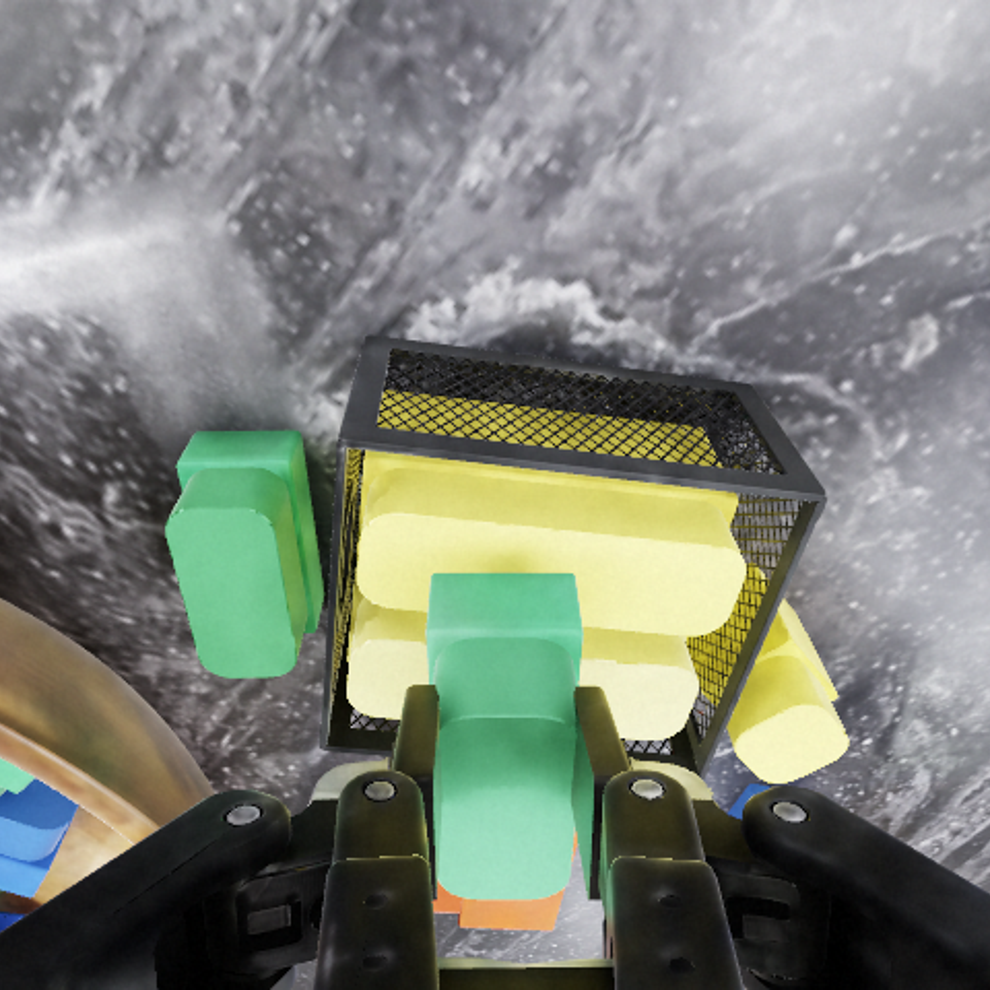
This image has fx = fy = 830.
**Is the gap between the fingertips and the black mesh basket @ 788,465 smaller than 16 centimeters? Reply YES or NO.**
YES.

**Is the blue block @ 19,844 to your left, gripper-wise? Reply YES or NO.**
YES.

**How far does the hand need to go straight ahead to be even with the blue block @ 19,844? Reply in plain English.**
Roughly 10.6 centimeters ahead of the tips.

